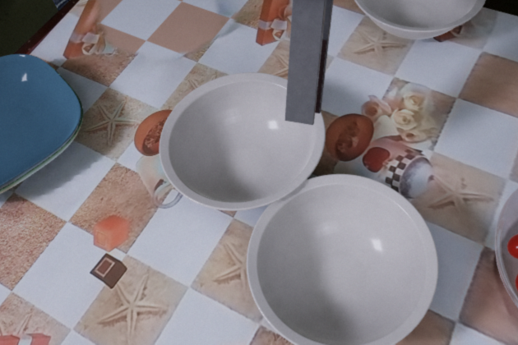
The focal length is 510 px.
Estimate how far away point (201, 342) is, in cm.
37.7
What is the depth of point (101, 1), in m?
0.589
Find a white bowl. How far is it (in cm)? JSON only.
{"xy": [358, 250], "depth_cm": 40.5}
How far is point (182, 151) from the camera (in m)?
0.437
